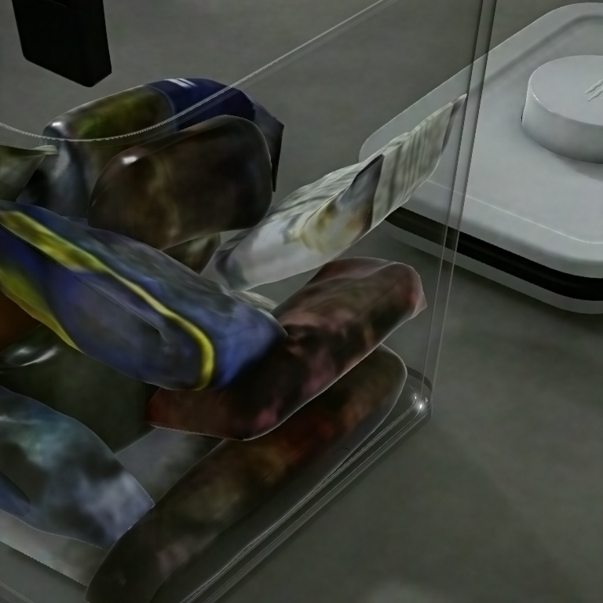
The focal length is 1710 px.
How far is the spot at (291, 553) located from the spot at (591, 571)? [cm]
7.7 cm

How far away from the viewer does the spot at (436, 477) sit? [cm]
46.7 cm

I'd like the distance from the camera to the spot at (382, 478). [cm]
46.6 cm

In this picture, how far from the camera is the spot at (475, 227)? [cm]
51.7 cm

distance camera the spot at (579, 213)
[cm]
52.6 cm

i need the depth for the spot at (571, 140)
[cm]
55.0 cm

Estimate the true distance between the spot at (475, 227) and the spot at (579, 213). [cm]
3.5 cm

